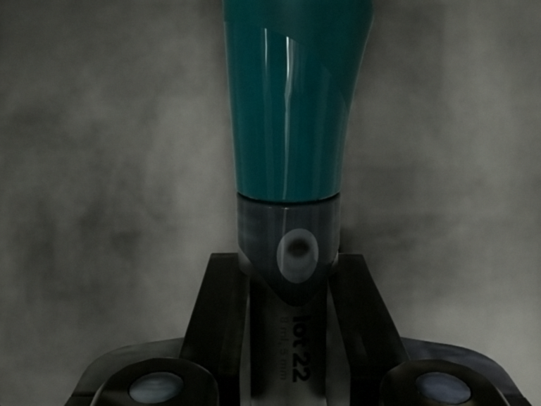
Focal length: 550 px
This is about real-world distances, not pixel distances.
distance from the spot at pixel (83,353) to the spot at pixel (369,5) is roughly 92 mm
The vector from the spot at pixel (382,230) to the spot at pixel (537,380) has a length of 46 mm.
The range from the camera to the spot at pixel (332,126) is 77 mm.
